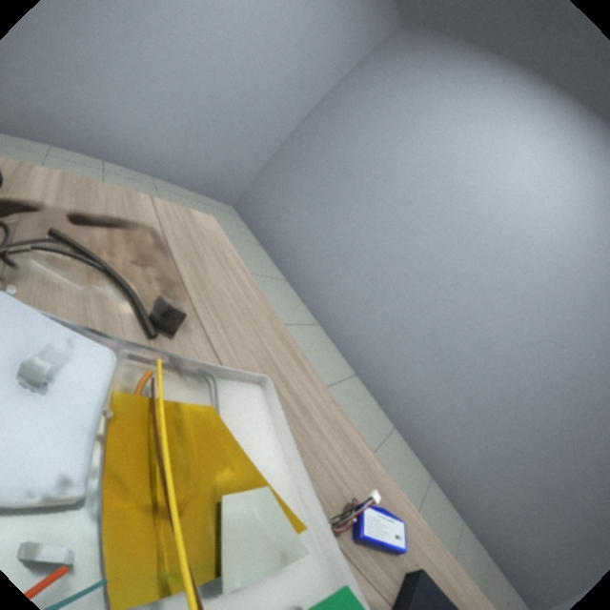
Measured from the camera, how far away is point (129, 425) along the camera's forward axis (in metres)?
0.08

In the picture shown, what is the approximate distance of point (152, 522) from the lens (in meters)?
0.06

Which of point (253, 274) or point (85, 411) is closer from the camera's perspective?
point (85, 411)

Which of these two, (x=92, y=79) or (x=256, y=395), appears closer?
(x=256, y=395)

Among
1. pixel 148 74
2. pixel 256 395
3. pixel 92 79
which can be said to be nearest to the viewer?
pixel 256 395

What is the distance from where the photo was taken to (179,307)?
214 mm

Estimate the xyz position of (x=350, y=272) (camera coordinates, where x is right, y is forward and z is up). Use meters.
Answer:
(0.277, 1.681, 0.201)

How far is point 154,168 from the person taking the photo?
161.4cm

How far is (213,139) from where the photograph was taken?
1.72m

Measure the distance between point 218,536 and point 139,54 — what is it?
6.475 ft

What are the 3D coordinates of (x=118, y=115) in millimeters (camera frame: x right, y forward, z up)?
(-1148, 1159, 1166)

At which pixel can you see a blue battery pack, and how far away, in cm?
[374, 523], 19.2 cm

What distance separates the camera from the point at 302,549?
0.291 ft

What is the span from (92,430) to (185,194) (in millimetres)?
2121

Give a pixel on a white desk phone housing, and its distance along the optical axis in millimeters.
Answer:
(213, 380), 165 millimeters

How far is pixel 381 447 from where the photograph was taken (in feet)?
4.01

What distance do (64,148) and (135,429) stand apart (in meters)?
2.01

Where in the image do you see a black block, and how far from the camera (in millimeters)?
(163, 313), 211 millimeters

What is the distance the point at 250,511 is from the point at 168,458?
0.04 metres

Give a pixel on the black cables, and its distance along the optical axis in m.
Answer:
(110, 271), 0.208 m

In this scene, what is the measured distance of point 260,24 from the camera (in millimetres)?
1127
